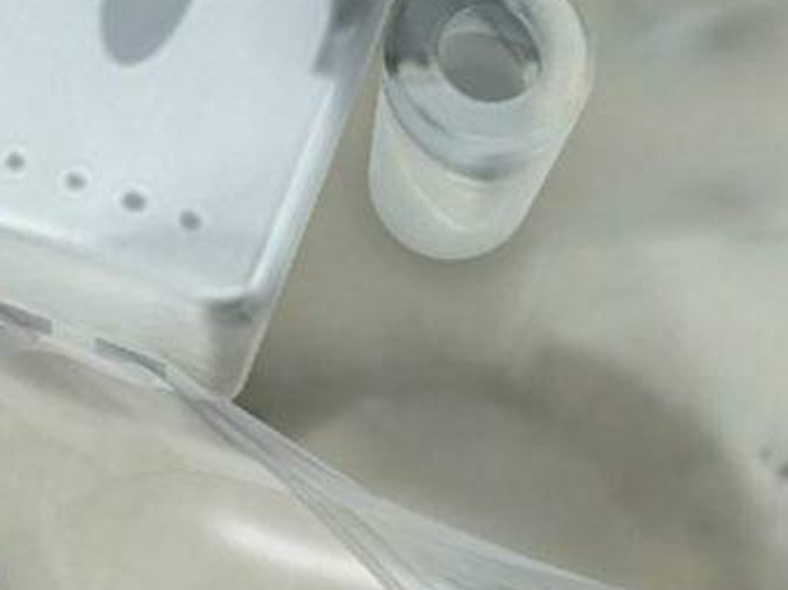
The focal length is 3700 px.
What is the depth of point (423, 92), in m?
0.70
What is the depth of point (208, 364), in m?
0.73
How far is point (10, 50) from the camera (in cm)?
70.7
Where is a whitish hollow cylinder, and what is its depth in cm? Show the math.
Pixel: (474, 138)
Opposite edges: (378, 97), (575, 120)
Size in pixels = √((575 − 378)² + (120 − 97)²) = 198 px
Actual size ≈ 4.0 cm
Depth = focal length × actual size ÷ size in pixels = 3700 × 4.0 ÷ 198 = 74.7 cm
